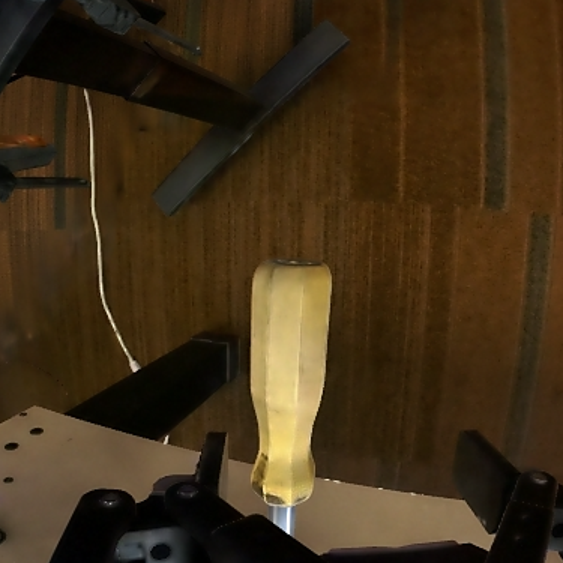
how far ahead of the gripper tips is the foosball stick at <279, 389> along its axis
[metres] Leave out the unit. 0.048
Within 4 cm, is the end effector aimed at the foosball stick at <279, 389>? Yes.
